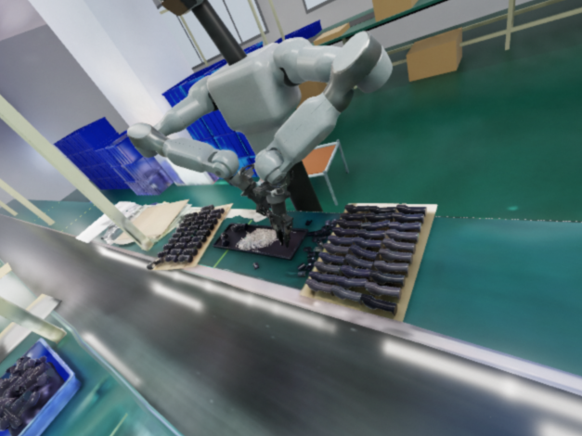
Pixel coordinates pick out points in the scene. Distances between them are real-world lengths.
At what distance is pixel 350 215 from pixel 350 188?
162.8cm

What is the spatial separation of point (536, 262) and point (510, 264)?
0.05 metres

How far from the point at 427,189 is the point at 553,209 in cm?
73.3

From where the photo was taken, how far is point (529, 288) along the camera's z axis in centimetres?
62.2

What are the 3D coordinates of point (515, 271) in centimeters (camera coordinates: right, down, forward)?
(54.3, 13.2, 66.2)

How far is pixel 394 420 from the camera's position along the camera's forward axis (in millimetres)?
532

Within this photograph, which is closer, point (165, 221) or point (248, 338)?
point (248, 338)

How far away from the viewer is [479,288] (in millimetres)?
663

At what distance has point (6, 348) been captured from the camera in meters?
1.33

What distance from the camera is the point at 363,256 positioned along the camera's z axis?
33.20 inches

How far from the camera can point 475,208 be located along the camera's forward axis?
1841 millimetres

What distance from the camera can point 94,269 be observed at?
1623 millimetres

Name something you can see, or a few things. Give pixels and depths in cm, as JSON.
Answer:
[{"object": "dark rectangular tray", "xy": [235, 237], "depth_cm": 126.0}, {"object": "cardboard sheet", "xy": [144, 223], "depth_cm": 177.7}]

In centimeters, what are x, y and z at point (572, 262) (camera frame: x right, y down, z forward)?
(64.2, 10.6, 62.8)

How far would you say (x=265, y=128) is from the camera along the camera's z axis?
3.615 ft

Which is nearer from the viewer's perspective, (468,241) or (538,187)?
(468,241)

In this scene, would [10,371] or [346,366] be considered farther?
[10,371]

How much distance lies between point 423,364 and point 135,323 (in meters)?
1.06
